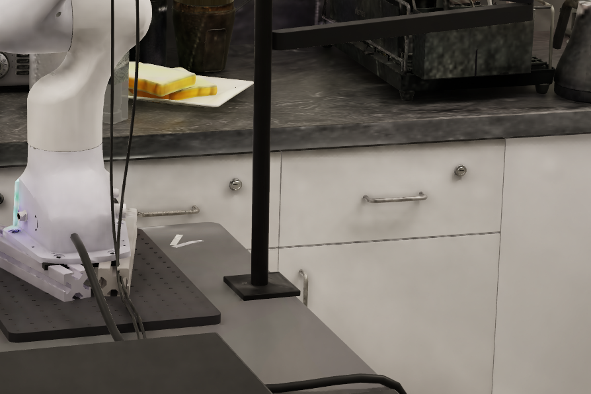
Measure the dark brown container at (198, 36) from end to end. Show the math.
Actual span: about 12.3 cm
Endpoints: (201, 73), (204, 6)
Span in the image = sqrt((204 - 201)^2 + (73 - 6)^2) = 67 px
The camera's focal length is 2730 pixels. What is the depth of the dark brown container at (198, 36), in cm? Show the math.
Distance = focal length * actual span / span in the image = 2730 * 12.3 / 67 = 501.2 cm
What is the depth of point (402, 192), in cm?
456.7
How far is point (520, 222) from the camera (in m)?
4.650
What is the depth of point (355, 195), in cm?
454.1
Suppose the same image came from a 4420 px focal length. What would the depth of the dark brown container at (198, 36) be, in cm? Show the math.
Distance = focal length * actual span / span in the image = 4420 * 12.3 / 67 = 811.4 cm
